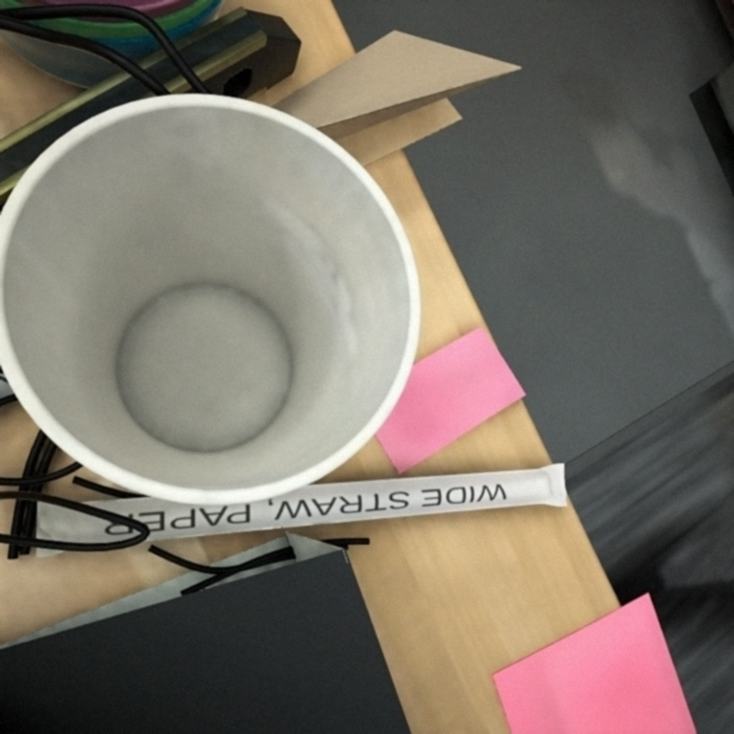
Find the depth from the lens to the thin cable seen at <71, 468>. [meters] 0.203 metres
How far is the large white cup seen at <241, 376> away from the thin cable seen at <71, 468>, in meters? 0.075 metres
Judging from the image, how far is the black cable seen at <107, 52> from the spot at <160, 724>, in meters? 0.213 metres
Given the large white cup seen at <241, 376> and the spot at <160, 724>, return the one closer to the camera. The spot at <160, 724>
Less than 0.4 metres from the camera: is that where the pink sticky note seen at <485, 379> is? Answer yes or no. Yes
